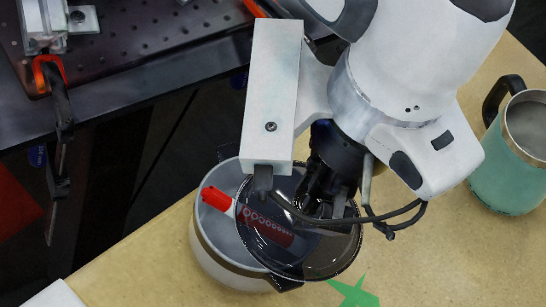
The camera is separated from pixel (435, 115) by 90 centimetres.
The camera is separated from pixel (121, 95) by 126 centimetres.
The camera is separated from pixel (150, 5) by 131 centimetres.
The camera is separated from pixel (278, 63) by 95 centimetres.
